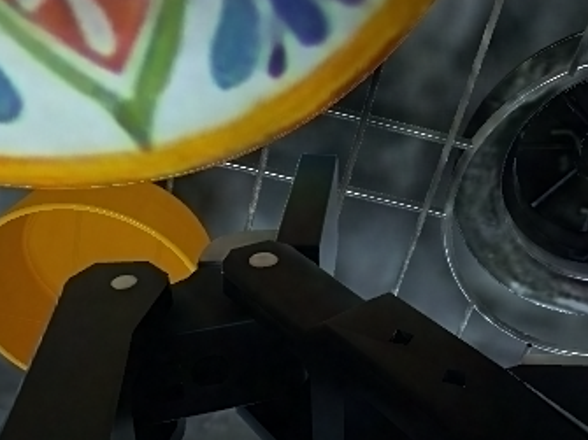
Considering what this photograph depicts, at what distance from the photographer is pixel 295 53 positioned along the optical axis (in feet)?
0.692

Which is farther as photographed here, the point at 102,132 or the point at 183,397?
the point at 102,132

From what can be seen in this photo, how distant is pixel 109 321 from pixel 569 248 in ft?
0.782

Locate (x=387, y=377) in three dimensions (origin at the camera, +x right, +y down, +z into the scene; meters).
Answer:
(0.010, 0.017, 0.088)

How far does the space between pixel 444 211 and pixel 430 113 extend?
35 mm

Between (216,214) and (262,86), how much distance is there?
0.291 ft

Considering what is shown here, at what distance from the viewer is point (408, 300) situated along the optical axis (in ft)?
1.013

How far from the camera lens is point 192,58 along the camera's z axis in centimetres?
21.8

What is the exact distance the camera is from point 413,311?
9.7cm

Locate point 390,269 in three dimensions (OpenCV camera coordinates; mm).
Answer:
(37, 19, 303)

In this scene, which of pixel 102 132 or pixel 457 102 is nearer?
pixel 102 132

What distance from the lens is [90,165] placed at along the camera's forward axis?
23.8 cm

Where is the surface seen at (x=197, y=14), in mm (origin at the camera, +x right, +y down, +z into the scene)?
(-25, -54, 213)

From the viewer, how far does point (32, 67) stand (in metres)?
0.227

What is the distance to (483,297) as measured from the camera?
30.8 cm

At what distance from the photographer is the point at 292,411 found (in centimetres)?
12.2

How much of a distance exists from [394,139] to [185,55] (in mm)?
87

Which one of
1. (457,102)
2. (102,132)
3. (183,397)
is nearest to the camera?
(183,397)

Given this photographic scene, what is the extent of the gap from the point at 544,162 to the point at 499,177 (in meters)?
0.032

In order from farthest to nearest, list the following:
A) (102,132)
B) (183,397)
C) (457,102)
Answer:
(457,102) > (102,132) > (183,397)

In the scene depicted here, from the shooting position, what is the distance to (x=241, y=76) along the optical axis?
217 millimetres
